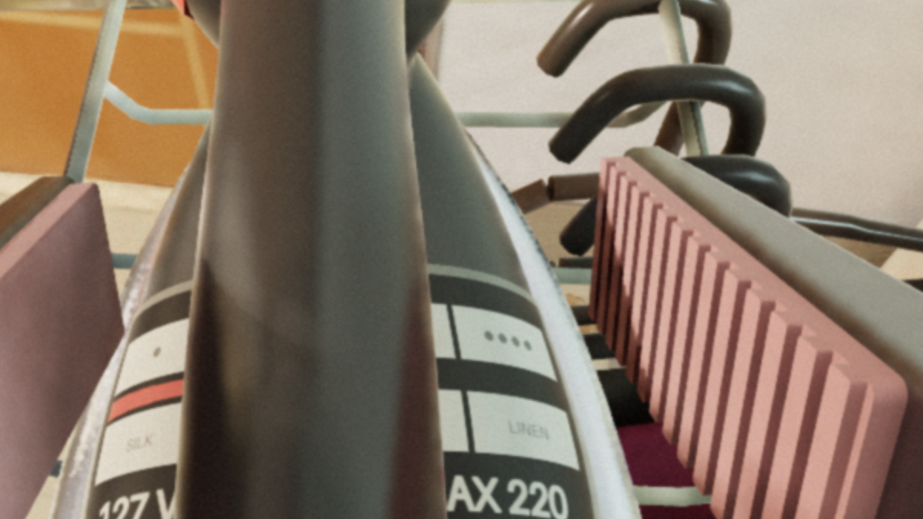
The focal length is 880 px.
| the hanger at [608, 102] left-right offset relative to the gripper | Right: 0.07 metres |
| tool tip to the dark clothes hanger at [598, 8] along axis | 0.16 metres |
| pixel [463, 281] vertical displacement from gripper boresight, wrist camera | Down: 0.02 metres |
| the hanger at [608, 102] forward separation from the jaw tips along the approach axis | 0.12 metres |
